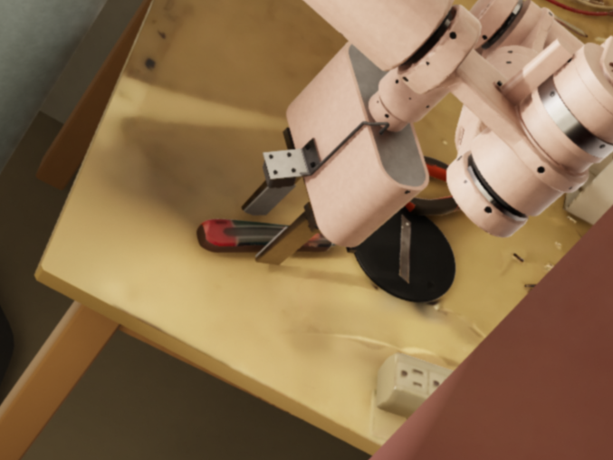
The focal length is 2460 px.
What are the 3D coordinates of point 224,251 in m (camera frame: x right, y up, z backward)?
(-0.072, -0.019, -2.151)

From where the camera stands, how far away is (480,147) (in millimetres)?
1696

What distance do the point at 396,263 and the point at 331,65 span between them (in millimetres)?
241

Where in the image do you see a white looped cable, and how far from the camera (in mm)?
[580, 1], 2560 mm

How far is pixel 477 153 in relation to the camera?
1695 millimetres

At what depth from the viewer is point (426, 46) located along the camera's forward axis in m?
1.65

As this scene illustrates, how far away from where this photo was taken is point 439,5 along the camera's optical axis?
1641mm

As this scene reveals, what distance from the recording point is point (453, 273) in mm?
2266

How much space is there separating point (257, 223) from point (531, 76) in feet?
1.79

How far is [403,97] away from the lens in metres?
2.01

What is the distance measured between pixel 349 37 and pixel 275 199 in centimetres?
53.4

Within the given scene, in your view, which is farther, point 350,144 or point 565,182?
point 350,144

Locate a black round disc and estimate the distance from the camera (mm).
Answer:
(425, 244), 2271 mm

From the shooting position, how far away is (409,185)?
6.624ft

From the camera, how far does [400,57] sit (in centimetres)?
164.5

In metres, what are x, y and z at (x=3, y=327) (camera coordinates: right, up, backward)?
(-0.357, -0.114, -2.899)

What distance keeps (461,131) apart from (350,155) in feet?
0.83

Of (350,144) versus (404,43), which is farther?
(350,144)

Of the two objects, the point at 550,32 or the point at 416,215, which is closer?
the point at 550,32
